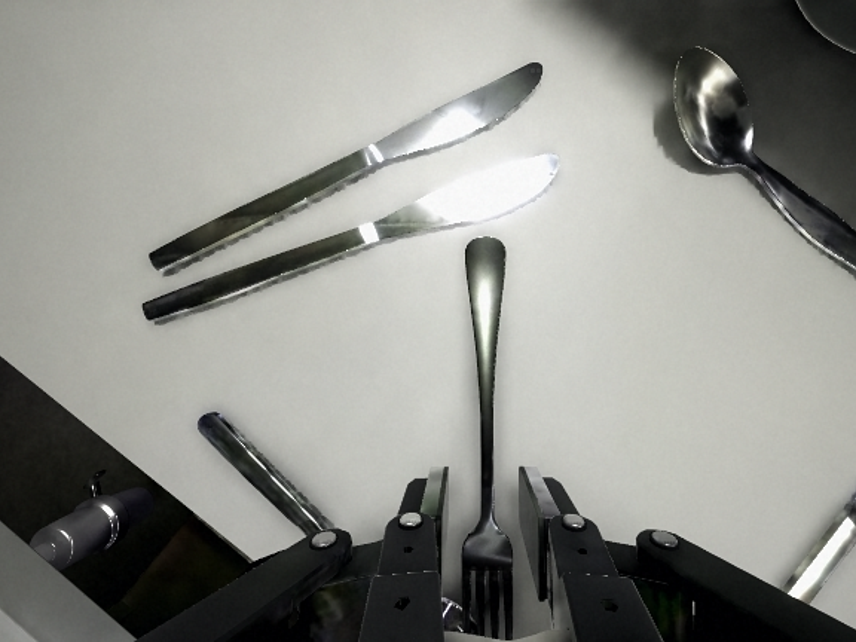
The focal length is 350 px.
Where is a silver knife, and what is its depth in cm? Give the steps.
Pixel: (214, 231)
Endpoints: (153, 266), (540, 78)
Apparent size = √((540 - 153)² + (266 - 78)²) = 430 px
Actual size ≈ 21.2 cm
Depth = focal length × actual size / apparent size = 350 × 21.2 / 430 = 17.3 cm
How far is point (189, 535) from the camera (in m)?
0.444
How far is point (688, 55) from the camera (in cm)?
15.5
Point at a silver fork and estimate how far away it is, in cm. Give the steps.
Pixel: (485, 544)
Endpoints: (486, 236), (486, 570)
Apparent size = 570 - 236 = 334 px
Actual size ≈ 16.1 cm
Depth = focal length × actual size / apparent size = 350 × 16.1 / 334 = 16.9 cm
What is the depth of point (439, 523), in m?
0.092
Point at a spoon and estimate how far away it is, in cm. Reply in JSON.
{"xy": [717, 109], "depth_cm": 17.0}
